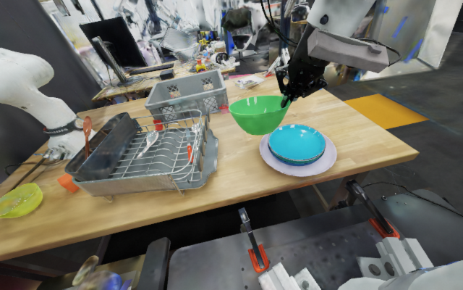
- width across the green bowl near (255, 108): 127 mm.
